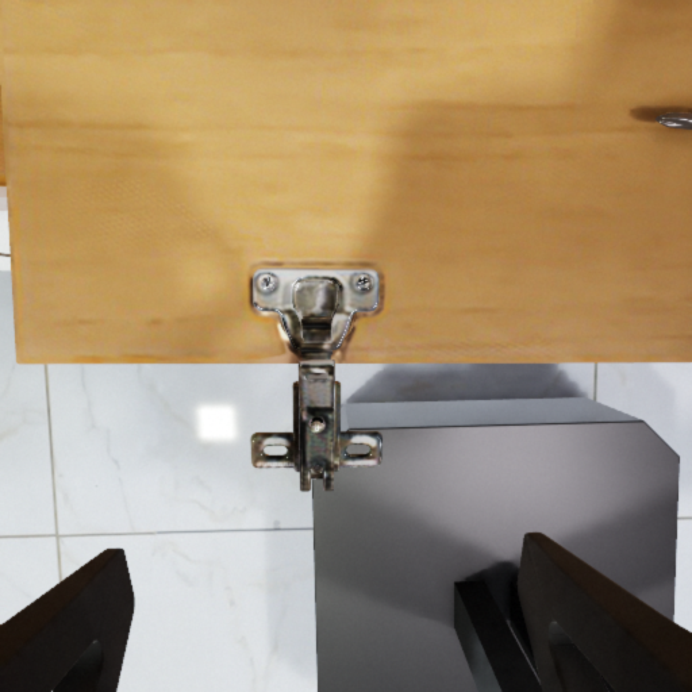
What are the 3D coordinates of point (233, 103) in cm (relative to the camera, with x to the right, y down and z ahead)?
(-3.7, -8.1, 18.9)

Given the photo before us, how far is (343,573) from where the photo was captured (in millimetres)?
935

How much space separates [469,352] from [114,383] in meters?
1.07

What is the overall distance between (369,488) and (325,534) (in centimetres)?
10.5

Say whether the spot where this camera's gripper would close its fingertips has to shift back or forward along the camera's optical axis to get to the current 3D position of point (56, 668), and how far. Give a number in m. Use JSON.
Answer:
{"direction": "back", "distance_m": 0.028}

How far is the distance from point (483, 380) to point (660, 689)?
1.13m

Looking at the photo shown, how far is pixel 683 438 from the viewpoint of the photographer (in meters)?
1.19

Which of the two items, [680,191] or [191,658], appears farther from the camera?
[191,658]

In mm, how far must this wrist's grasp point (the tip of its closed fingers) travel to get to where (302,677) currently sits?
1298

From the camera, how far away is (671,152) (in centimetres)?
19.8

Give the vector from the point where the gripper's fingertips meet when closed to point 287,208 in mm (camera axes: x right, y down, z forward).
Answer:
(-17, -87, 88)

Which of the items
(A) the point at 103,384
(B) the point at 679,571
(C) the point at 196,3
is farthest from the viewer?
(B) the point at 679,571

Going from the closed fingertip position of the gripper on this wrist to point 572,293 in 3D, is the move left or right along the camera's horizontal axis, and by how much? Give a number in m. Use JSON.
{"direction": "right", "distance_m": 0.084}

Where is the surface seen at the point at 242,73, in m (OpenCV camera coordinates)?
(-0.034, -0.090, 0.188)

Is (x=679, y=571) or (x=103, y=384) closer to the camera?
(x=103, y=384)

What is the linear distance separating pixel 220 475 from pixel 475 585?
540 mm

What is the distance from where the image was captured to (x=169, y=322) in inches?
7.67

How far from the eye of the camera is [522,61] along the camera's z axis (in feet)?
0.63

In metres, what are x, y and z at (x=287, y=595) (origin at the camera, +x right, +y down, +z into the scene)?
(-0.124, 0.525, 1.196)

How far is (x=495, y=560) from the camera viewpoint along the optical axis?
37.03 inches

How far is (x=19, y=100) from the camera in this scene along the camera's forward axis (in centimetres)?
18.5

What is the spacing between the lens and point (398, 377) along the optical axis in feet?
3.80

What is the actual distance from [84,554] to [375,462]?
1.17 meters

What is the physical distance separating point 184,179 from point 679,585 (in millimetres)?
1408

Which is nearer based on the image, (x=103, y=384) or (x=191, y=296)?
(x=191, y=296)

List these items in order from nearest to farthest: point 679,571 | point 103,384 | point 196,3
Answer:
point 196,3
point 103,384
point 679,571

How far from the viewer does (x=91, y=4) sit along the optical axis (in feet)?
0.60
